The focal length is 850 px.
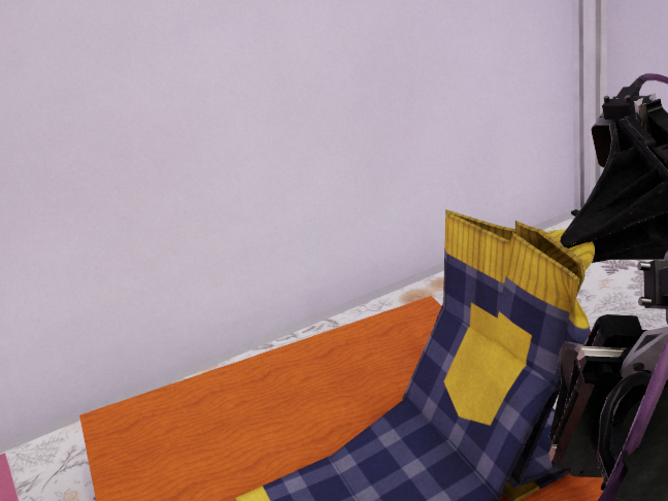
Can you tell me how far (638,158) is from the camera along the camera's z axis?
59.4cm

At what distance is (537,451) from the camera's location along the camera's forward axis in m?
0.626

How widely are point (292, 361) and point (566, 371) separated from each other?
1.066 ft

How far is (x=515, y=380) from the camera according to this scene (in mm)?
596

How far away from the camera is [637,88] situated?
2.197 ft

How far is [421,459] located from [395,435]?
0.119 ft

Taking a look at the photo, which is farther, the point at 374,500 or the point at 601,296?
the point at 601,296

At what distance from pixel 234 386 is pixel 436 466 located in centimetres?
22.7

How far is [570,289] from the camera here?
0.540 m

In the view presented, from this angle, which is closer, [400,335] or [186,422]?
[186,422]

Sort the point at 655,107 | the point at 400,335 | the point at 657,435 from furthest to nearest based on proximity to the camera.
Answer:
the point at 400,335 > the point at 655,107 > the point at 657,435

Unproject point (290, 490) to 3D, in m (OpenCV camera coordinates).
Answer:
(-0.033, 0.182, 0.641)

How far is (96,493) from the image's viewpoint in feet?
2.213

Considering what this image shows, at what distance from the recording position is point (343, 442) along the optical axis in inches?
27.01

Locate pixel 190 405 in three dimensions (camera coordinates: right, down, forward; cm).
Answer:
(-12.9, 13.9, 75.8)

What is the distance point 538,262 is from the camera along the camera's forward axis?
56.5 centimetres

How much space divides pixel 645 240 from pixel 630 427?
25.9cm

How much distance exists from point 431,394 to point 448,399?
0.022 metres

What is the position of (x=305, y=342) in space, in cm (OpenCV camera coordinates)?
(-2.8, 9.0, 82.0)

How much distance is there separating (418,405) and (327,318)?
1.108 feet

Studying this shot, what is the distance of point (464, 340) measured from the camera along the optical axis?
65.3cm

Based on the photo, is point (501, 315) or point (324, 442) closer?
point (501, 315)

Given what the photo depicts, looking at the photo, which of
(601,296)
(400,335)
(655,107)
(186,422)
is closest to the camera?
(655,107)
